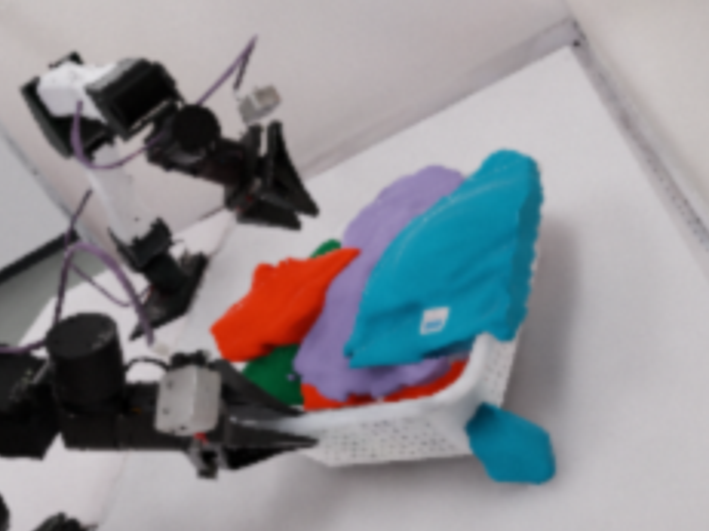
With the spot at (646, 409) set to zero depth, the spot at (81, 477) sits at 38 cm.
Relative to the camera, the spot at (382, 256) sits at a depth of 73 cm.
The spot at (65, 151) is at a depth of 105 cm.
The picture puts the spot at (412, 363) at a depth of 64 cm.
